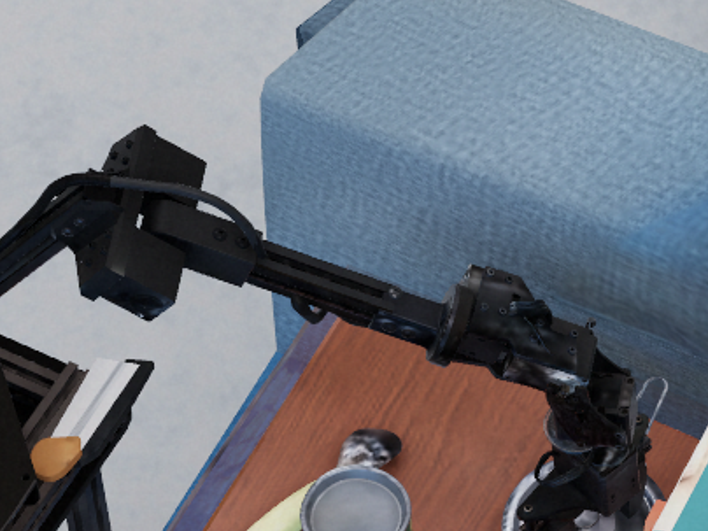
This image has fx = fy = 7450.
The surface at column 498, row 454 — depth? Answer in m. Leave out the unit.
4.6
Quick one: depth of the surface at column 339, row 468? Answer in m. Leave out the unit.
4.5
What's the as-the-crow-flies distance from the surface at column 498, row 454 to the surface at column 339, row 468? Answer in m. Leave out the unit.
0.1
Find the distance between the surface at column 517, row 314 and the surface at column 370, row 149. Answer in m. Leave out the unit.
0.4
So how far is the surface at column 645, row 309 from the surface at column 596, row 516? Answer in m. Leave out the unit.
0.2
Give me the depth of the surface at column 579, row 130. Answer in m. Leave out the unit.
4.6
